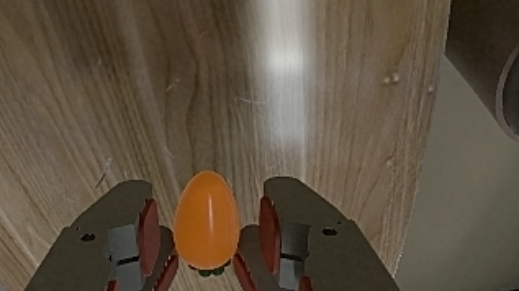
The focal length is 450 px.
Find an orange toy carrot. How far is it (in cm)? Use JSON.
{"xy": [205, 216], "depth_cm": 21.1}
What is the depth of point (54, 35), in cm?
28.5
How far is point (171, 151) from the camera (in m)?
0.35
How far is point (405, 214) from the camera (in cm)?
40.9
